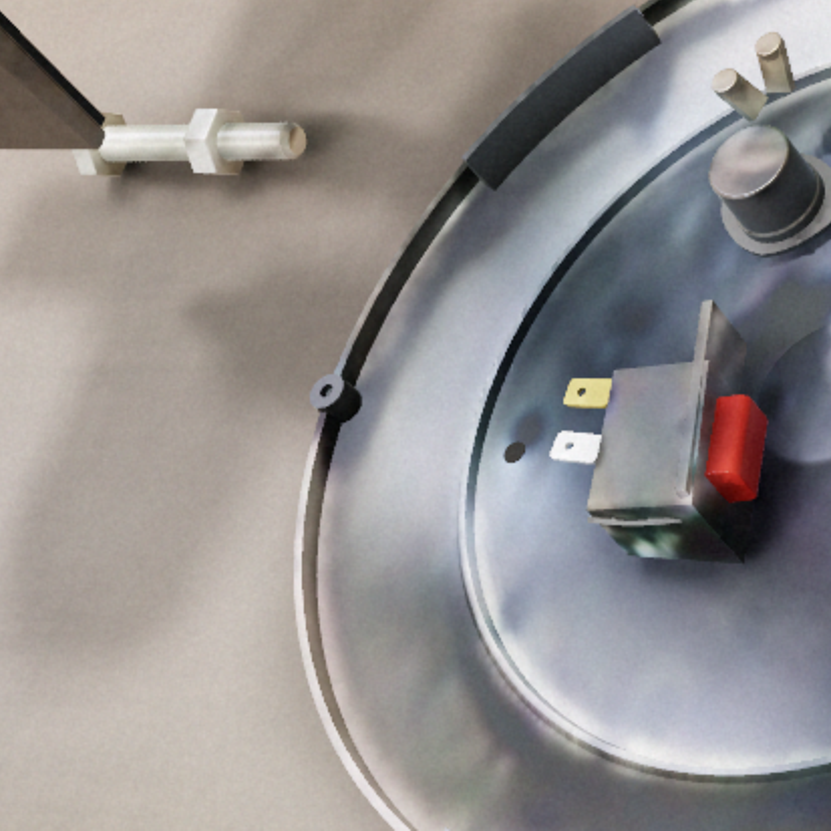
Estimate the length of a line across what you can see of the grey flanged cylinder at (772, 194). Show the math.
Real size ≈ 2.3 cm
Opposite edges: (722, 144), (816, 238)
Size in pixels = √((816 − 722)² + (238 − 144)²) = 133 px
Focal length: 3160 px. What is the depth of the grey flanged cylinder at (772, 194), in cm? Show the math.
Depth = focal length × real size / size in pixels = 3160 × 2.3 / 133 = 54.6 cm
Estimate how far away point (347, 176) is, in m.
0.617
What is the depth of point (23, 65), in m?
0.574
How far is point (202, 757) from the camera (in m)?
0.553
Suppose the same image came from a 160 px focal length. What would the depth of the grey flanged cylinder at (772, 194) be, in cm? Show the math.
Depth = focal length × real size / size in pixels = 160 × 2.3 / 133 = 2.8 cm
